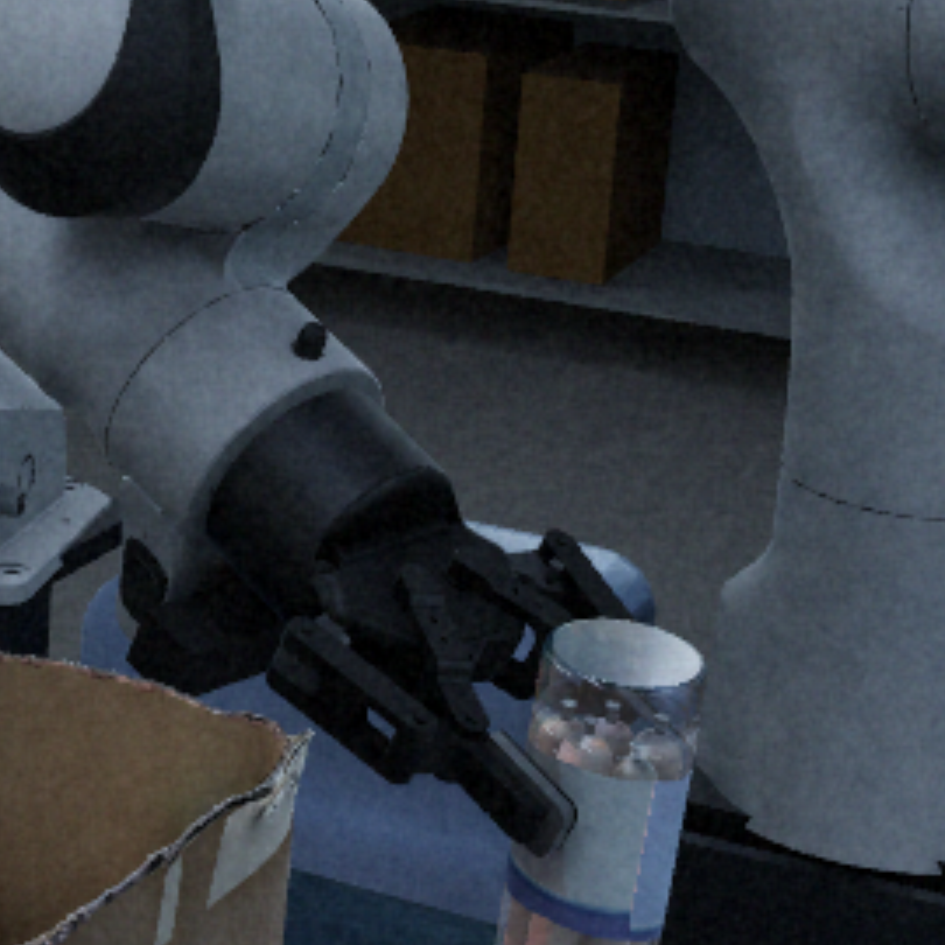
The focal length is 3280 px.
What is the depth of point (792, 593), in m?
1.297
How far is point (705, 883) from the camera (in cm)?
131.7
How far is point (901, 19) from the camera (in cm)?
121.5
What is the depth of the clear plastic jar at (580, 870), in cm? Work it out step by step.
Actual span: about 5.1 cm
Edges: (508, 857), (668, 886)
Apparent span = sqrt((668 - 508)^2 + (886 - 857)^2) = 163 px
Depth = focal length * actual span / apparent span = 3280 * 5.1 / 163 = 102.6 cm
